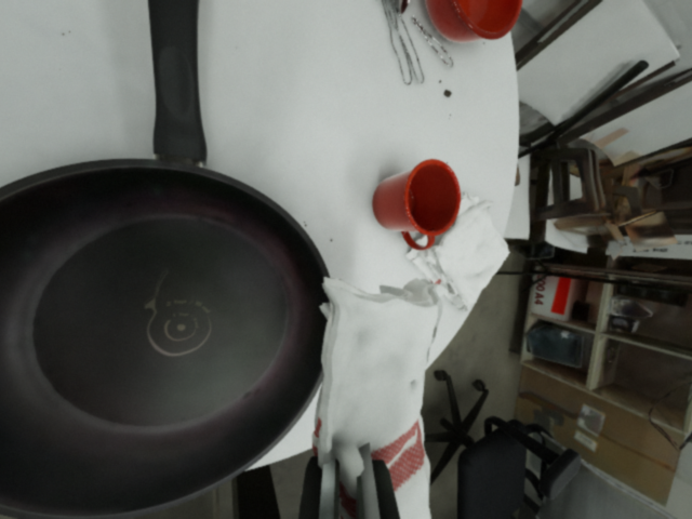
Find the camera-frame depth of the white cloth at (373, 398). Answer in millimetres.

105 mm

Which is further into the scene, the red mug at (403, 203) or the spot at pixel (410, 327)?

the red mug at (403, 203)

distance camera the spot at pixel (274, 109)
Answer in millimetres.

283 mm

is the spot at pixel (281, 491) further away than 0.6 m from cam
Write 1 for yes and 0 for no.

1

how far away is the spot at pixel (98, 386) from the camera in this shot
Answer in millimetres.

230 mm

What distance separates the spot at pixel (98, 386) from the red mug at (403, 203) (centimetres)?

36.4 cm

